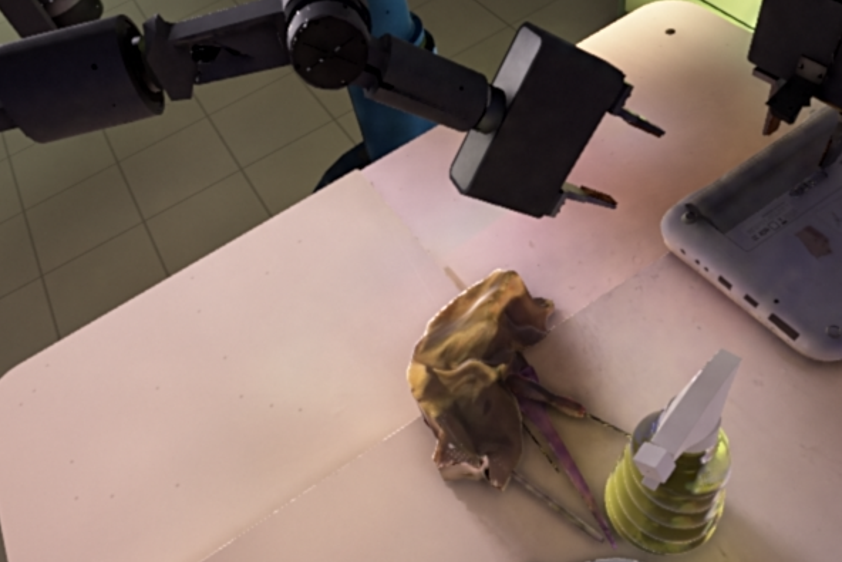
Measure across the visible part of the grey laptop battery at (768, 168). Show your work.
Physical size ~ 4.7 cm
Opposite edges: (759, 154), (784, 192)
Size in the image = sqrt((784 - 759)**2 + (192 - 154)**2) = 45 px
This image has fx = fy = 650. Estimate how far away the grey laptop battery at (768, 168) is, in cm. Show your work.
Depth = focal length * physical size / size in the image = 650 * 4.7 / 45 = 67.9 cm
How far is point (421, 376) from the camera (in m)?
0.574
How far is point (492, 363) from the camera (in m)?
0.591
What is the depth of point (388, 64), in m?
0.456
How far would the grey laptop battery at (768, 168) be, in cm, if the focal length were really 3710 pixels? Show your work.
Depth = focal length * physical size / size in the image = 3710 * 4.7 / 45 = 387.5 cm
